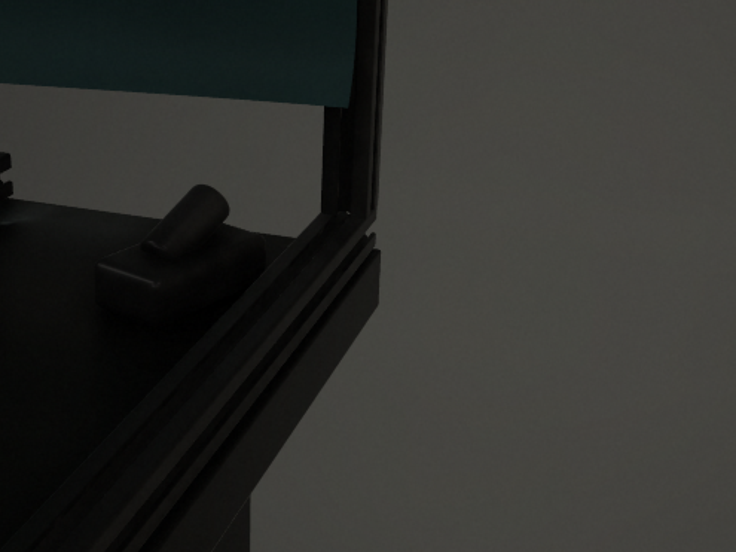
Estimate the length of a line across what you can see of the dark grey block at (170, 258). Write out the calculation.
True size ≈ 3.4 cm
Edges: (150, 232), (206, 305)
Apparent size = √((206 − 150)² + (305 − 232)²) = 92 px
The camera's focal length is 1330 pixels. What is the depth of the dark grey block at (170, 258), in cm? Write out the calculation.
Depth = focal length × true size ÷ apparent size = 1330 × 3.4 ÷ 92 = 49.2 cm
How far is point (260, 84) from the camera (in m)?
0.517
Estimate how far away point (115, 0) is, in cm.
52.1
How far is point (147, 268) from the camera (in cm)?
48.4
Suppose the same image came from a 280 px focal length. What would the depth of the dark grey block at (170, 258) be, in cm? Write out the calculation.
Depth = focal length × true size ÷ apparent size = 280 × 3.4 ÷ 92 = 10.3 cm
